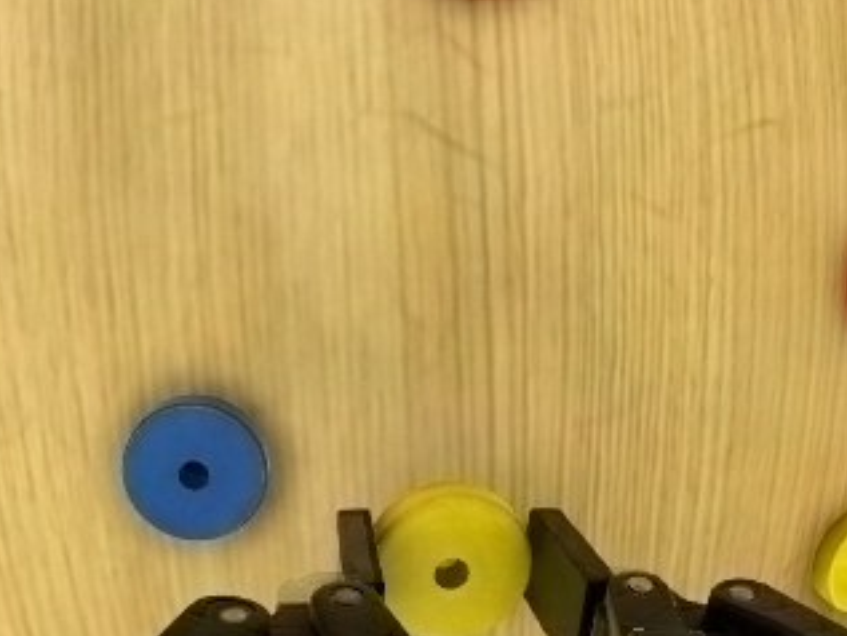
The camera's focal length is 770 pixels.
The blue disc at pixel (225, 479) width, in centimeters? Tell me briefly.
Looks like 3.7 centimeters.

